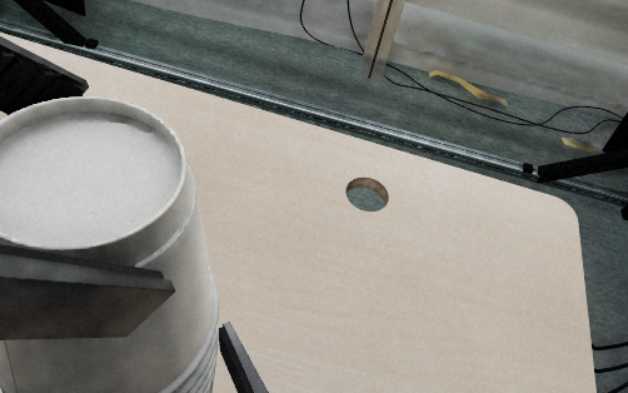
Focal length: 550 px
Prompt: Looking at this photo, what's the depth of point column 198, row 293 in centimeters? Tell me briefly.
Response: The camera is 20.7 cm from point column 198, row 293.

Prompt: How far does the camera sit from point column 26, row 167 in centimeters? Tell me briefly.
Response: Somewhere near 17.1 cm.

Prompt: need distance point column 26, row 167 to point column 90, row 344
Use centimeters. Tell me briefly.
Response: It comes to 5.7 cm.

Prompt: Compute the depth of point column 275, row 329 in camera coordinates. Use centimeters. Tell me briefly.
Response: The camera is 49.6 cm from point column 275, row 329.

Prompt: How much distance separates the camera from point column 125, row 30 in centimeters? Tell me briefly.
Response: That's 189.9 cm.

Prompt: Can you tell how far point column 90, row 344 is from the camera in centimeters? Tell me briefly.
Response: Depth: 17.9 cm.

Prompt: is point column 484, row 11 closer than 80 cm to the camera
Write 1 for yes and 0 for no.
Response: 0

Prompt: Looking at this photo, what's the depth of point column 115, row 16 in centimeters? Tell me briefly.
Response: That's 193.7 cm.

